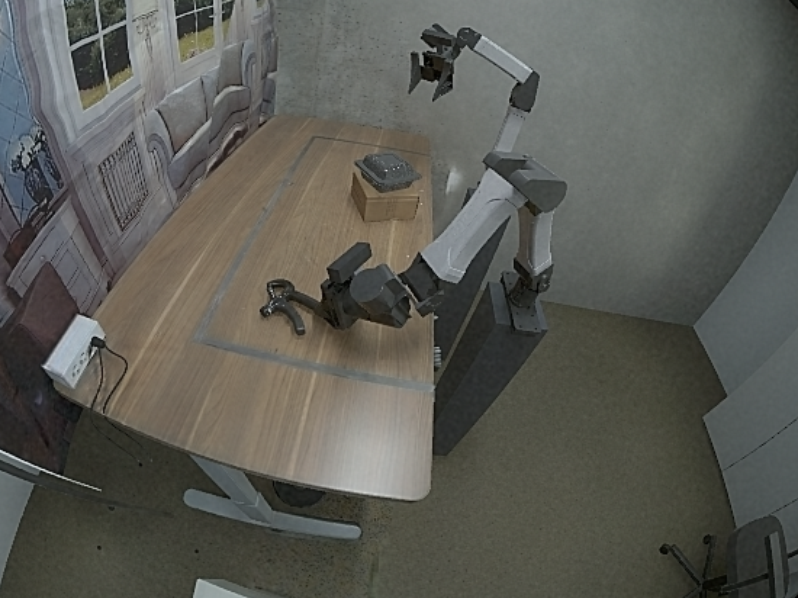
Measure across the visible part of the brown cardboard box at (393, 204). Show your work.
Actual size ≈ 19.9 cm
Opposite edges: (351, 193), (416, 210)
Size in the image = √((416 - 351)² + (210 - 193)²) = 67 px
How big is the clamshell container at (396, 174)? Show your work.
Actual size ≈ 12.4 cm
Opposite edges: (373, 154), (402, 188)
Size in the image = √((402 - 373)² + (188 - 154)²) = 45 px
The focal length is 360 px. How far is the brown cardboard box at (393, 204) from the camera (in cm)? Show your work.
Distance = focal length × actual size / size in the image = 360 × 19.9 / 67 = 106.9 cm
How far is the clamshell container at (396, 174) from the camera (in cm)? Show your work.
Distance = focal length × actual size / size in the image = 360 × 12.4 / 45 = 99.2 cm
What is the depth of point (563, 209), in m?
1.772
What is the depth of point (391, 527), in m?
1.107
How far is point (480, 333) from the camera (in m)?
0.888
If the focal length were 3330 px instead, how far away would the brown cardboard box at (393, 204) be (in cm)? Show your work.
Distance = focal length × actual size / size in the image = 3330 × 19.9 / 67 = 989.1 cm
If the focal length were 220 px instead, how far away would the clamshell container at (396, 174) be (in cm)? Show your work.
Distance = focal length × actual size / size in the image = 220 × 12.4 / 45 = 60.6 cm
